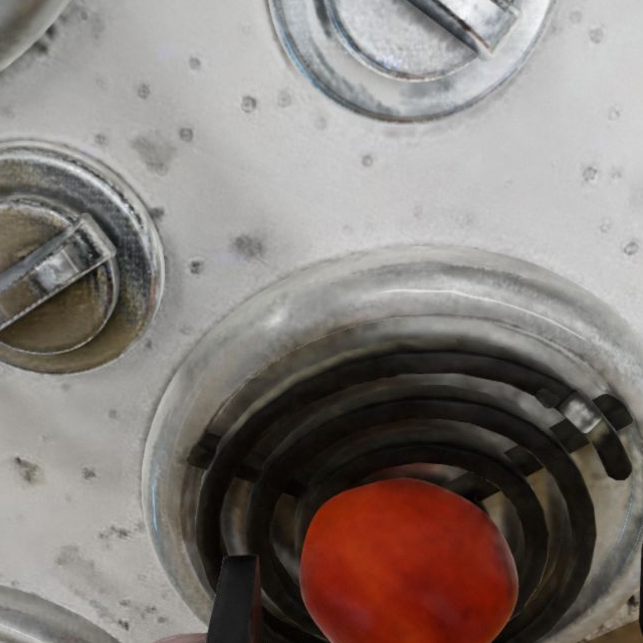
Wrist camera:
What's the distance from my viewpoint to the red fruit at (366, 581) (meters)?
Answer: 0.140 m
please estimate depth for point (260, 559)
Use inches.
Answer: 7.1 in
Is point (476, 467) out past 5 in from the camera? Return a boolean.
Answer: true
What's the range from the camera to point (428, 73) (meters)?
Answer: 0.141 m
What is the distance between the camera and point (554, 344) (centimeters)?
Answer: 16.6 cm
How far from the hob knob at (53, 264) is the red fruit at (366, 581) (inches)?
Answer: 3.4 in
